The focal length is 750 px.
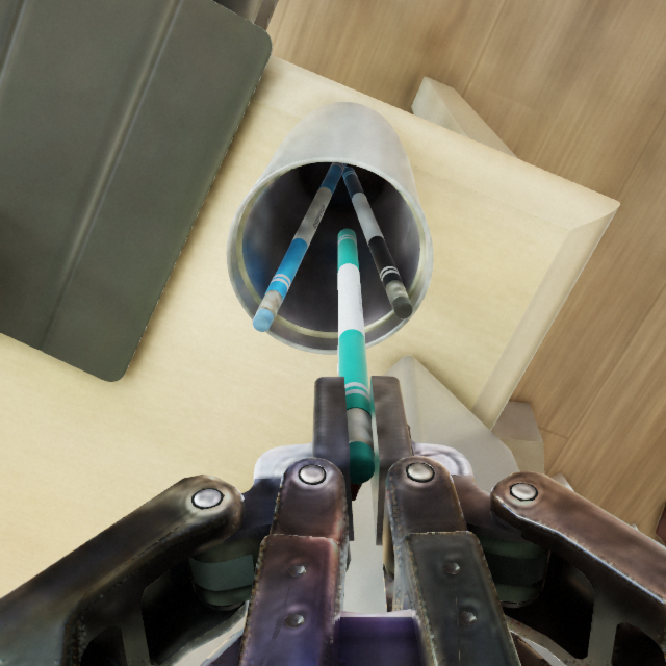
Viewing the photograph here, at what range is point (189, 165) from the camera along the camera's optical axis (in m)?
0.452

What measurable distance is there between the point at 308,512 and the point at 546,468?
1411mm

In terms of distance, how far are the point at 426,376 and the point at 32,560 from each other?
1.158 ft

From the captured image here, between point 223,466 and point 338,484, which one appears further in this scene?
point 223,466

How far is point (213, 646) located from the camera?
1.309ft

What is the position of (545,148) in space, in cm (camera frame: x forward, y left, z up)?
(120.9, -34.2, 29.7)

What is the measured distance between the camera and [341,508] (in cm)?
13.0

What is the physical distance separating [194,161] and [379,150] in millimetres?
175

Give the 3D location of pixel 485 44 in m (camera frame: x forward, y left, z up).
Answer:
(1.150, -0.233, 0.442)

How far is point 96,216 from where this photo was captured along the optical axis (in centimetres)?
46.8

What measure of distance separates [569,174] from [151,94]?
3.072 ft

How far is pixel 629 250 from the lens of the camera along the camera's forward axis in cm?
127.2

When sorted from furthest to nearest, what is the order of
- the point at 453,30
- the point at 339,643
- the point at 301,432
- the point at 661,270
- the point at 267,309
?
the point at 661,270, the point at 453,30, the point at 301,432, the point at 267,309, the point at 339,643

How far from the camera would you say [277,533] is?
123mm

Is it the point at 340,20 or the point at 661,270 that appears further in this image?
the point at 661,270

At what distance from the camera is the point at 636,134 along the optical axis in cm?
119.5

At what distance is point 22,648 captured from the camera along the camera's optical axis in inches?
4.03
